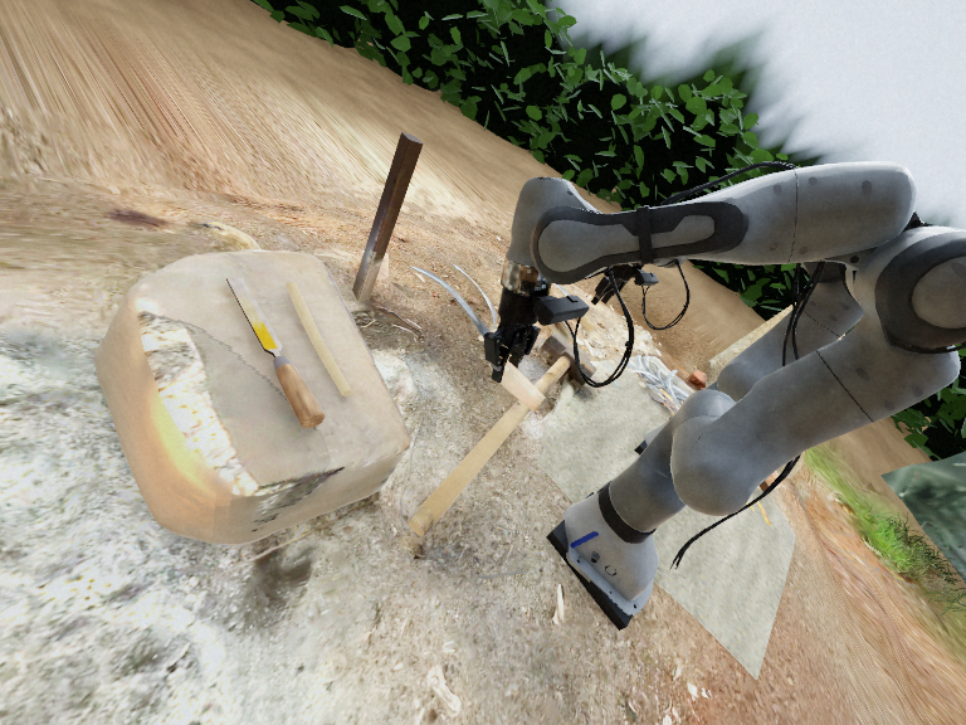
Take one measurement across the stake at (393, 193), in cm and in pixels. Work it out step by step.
Actual span ≈ 40.8 cm
Opposite edges: (358, 300), (413, 136)
Span in the image = √((413 − 358)² + (300 − 136)²) = 173 px
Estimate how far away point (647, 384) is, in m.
1.415
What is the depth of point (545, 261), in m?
0.490
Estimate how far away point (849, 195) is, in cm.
39.7
